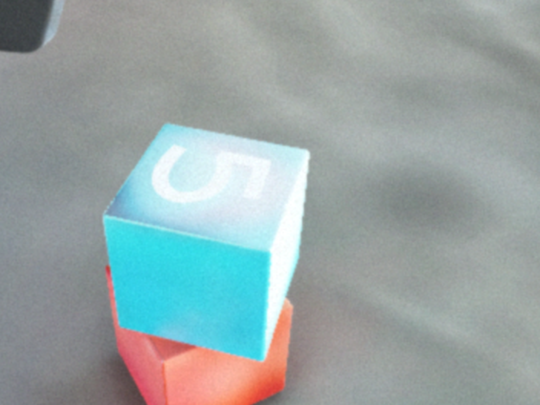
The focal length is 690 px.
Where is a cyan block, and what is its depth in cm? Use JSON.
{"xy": [204, 207], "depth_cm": 11.9}
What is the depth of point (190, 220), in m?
0.116
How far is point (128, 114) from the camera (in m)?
0.247
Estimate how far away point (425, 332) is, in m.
0.177
